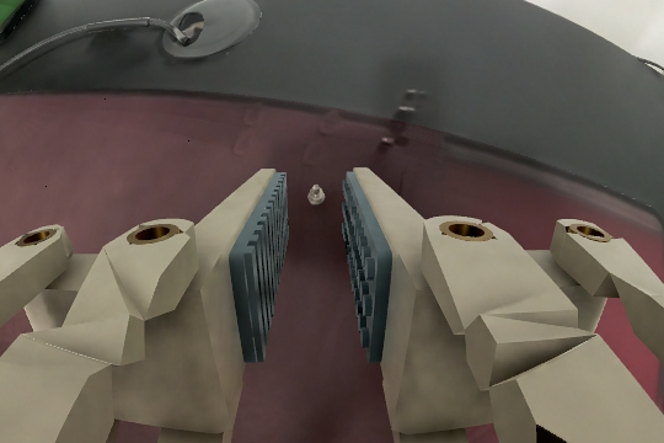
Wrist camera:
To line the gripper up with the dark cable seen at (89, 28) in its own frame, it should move 13.6 centimetres to the left and 8.7 centimetres up.
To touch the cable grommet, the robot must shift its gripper 4.5 centimetres to the left, 8.1 centimetres up and 10.7 centimetres forward.
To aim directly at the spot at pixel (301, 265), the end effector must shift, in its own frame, down.
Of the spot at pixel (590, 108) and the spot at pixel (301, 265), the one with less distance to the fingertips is the spot at pixel (301, 265).
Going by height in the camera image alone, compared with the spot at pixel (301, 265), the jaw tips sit higher.
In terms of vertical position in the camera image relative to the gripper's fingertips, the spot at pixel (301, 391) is further down.
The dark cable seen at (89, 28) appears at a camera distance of 15.1 centimetres.
